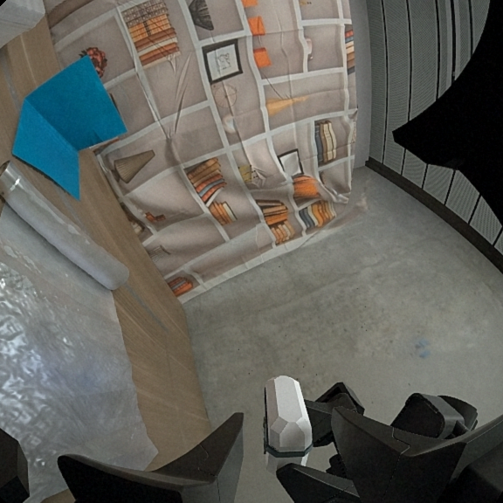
Side offset from my fingertips to the point at (30, 210), in cm?
Answer:
left: 31.5 centimeters
Estimate the vertical offset, in the tool frame, from the end-effector axis to the point at (30, 210). Report lengths in cm.
Answer:
up: 14.4 centimeters
The gripper should point straight at the point at (158, 466). How far must it move in each in-plane direction, in cm?
Answer:
left: 19.3 centimeters; down: 29.9 centimeters
tcp to the point at (158, 466) along the approach axis, how far
Report lengths in cm.
Answer:
approx. 23.8 centimeters
Moving forward 30 centimeters along where it's aimed, does the hand stay short of the point at (30, 210)?
Answer:
no
quick check: the point at (12, 345) left or right of the tool tip
Answer:
left
Along the tool's pointing axis, how far past the tip is the point at (12, 345), in cm?
Answer:
approx. 6.0 centimeters
